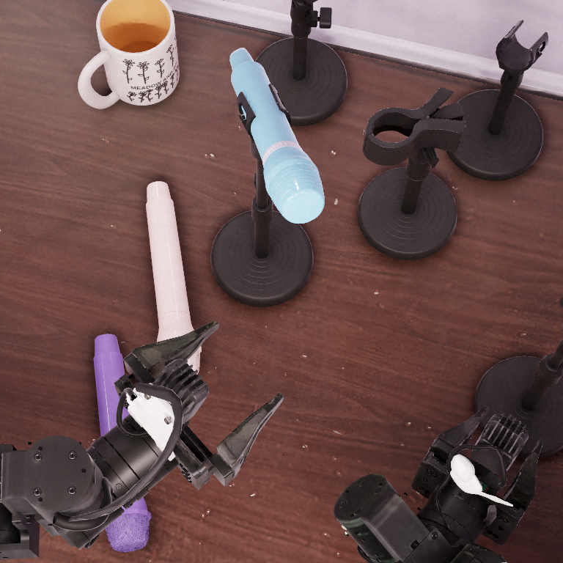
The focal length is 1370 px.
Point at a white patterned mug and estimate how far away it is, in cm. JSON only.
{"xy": [131, 37], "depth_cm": 162.2}
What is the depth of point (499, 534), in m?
1.28
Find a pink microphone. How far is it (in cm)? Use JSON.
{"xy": [171, 264], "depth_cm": 150.2}
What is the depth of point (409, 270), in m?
1.52
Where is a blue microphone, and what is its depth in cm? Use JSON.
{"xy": [294, 177], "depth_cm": 112.1}
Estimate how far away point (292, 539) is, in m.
1.42
